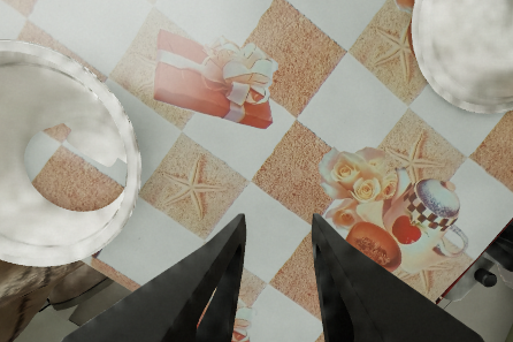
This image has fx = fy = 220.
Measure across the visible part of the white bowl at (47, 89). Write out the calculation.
Real size ≈ 12.6 cm
Edges: (65, 55), (65, 263)
Apparent size = 263 - 55 = 208 px
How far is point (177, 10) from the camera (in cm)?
16.6
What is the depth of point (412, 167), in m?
0.187
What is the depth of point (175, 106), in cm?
17.5
